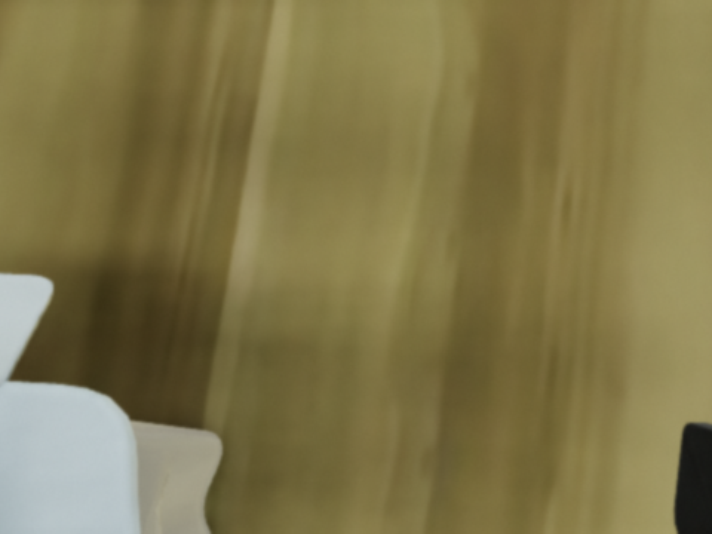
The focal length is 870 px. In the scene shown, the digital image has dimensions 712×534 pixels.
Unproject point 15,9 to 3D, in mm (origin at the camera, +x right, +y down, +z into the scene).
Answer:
(-129, -97, 334)

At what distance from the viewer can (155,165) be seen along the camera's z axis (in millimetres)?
321

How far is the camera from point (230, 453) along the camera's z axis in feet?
0.984

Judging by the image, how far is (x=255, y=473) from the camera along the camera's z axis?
0.298 meters

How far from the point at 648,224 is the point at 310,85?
135mm

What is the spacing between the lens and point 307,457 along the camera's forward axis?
0.980ft

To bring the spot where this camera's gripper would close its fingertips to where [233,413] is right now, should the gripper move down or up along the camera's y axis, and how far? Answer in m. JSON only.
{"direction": "down", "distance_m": 0.023}

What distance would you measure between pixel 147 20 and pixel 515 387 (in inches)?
7.62

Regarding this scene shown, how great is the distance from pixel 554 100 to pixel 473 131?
33 mm

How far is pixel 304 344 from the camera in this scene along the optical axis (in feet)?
1.005

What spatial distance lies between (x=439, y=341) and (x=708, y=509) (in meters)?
0.206

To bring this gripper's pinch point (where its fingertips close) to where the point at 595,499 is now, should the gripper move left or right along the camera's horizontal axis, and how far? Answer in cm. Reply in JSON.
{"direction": "right", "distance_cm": 8.5}

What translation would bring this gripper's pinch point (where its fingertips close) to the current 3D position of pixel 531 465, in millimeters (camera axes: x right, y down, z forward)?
(64, 41, 183)

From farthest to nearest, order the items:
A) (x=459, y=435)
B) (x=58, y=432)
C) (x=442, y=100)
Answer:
(x=442, y=100)
(x=459, y=435)
(x=58, y=432)

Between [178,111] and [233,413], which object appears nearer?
[233,413]

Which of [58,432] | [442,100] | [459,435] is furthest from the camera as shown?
[442,100]

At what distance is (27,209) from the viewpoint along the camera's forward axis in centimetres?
31.9

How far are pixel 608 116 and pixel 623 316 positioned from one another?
0.246ft

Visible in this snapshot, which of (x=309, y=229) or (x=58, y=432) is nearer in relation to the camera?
(x=58, y=432)

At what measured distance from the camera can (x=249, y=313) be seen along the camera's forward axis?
309 mm

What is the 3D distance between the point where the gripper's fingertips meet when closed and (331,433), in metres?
0.190

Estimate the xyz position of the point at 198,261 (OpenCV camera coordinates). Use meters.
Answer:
(-0.056, -0.002, 0.313)

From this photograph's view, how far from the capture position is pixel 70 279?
1.028 feet

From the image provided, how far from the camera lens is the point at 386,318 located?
0.307 metres

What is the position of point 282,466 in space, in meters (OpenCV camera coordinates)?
(-0.025, 0.068, 0.298)

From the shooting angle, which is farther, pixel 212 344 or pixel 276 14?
pixel 276 14

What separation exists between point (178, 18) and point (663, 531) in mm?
255
